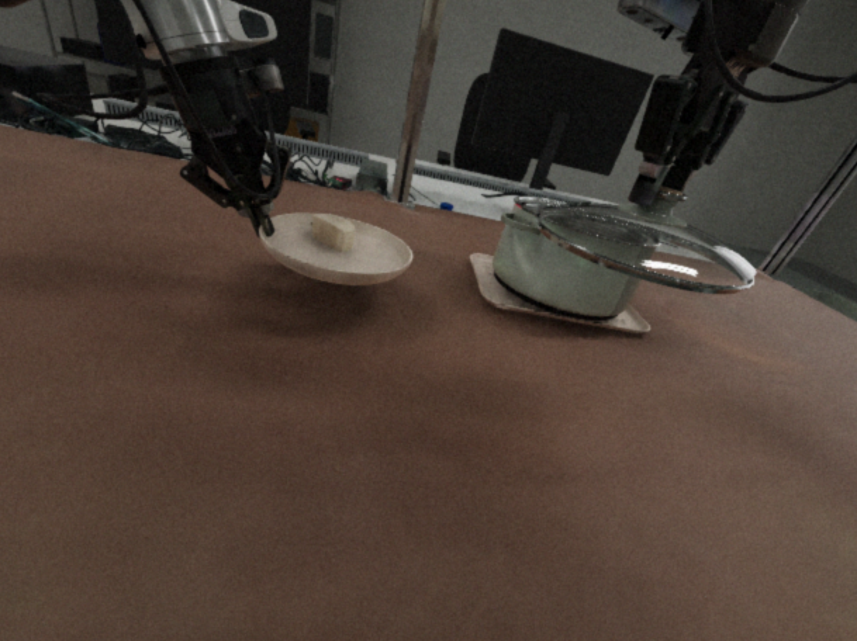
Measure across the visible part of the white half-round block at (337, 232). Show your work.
Physical span ~ 6.5 cm
Edges: (312, 220), (354, 241)
Span in the image = sqrt((354 - 312)**2 + (241 - 220)**2) = 47 px
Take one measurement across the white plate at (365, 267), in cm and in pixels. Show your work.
Physical span ~ 19.2 cm
Edges: (261, 240), (412, 259)
Span in the image = sqrt((412 - 261)**2 + (259 - 240)**2) = 152 px
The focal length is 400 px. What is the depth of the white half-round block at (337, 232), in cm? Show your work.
Depth = focal length * physical span / span in the image = 400 * 6.5 / 47 = 55.3 cm
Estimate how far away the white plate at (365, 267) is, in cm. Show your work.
Depth = focal length * physical span / span in the image = 400 * 19.2 / 152 = 50.5 cm
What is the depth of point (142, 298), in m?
0.473
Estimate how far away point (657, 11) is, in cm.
36.3
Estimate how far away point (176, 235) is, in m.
0.623
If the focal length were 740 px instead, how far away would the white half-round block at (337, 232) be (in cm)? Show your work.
Depth = focal length * physical span / span in the image = 740 * 6.5 / 47 = 102.3 cm
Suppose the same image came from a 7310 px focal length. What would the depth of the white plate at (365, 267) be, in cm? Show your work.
Depth = focal length * physical span / span in the image = 7310 * 19.2 / 152 = 923.4 cm
